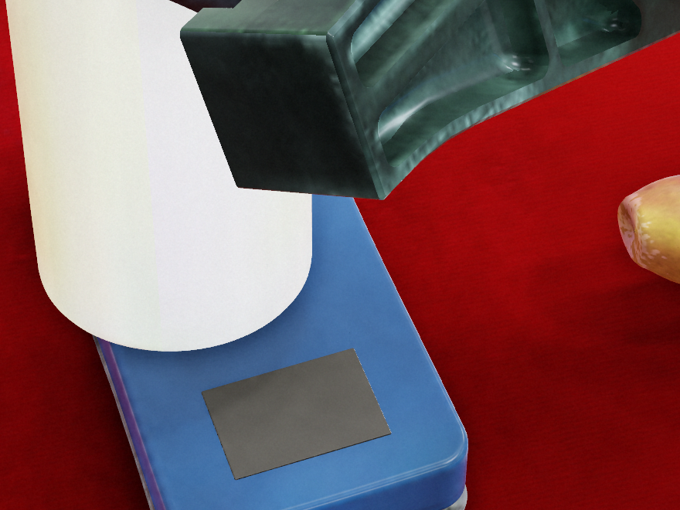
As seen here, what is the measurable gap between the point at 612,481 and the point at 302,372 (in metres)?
0.07

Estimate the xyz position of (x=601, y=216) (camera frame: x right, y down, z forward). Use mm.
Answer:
(54, -8, 433)

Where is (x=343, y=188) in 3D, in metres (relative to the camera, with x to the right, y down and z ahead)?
(0.000, -0.007, 0.215)

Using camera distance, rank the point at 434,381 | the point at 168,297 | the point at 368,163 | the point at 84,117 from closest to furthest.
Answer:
the point at 368,163 < the point at 84,117 < the point at 168,297 < the point at 434,381

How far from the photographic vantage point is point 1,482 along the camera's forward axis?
392 millimetres

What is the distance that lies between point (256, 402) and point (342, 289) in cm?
2.9

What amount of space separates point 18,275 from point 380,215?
75 mm

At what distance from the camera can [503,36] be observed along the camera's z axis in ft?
0.78

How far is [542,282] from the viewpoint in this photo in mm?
422

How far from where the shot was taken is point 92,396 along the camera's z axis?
40.4cm

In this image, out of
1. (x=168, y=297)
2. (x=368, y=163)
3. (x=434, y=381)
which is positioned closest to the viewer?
(x=368, y=163)

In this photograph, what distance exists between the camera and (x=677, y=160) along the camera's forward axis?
1.452 feet

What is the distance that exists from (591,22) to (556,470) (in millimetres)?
158

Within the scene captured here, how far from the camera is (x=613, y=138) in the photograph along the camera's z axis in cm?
44.6

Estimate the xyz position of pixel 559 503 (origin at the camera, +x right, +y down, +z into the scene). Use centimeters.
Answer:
(4.1, 4.6, 39.1)

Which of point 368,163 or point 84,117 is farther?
point 84,117

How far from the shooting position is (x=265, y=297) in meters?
0.36

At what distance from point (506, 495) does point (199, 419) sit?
0.06 meters

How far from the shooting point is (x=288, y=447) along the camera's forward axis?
1.199 feet

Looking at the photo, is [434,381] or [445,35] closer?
[445,35]

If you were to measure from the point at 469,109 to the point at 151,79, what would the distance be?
0.336 feet

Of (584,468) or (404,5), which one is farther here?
(584,468)

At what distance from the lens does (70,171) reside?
33.6cm
